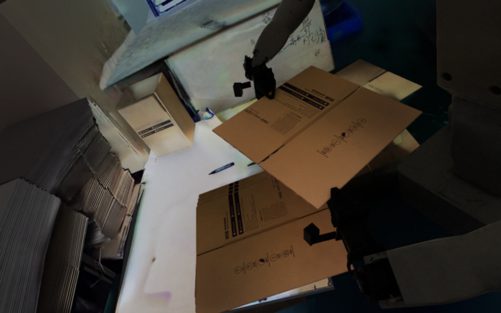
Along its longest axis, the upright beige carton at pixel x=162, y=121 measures 15.3 in.
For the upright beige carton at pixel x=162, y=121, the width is 10.4 in.
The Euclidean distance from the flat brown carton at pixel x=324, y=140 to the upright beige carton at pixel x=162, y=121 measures 34.0 in.
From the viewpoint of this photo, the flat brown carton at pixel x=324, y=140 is 33.1 in away.
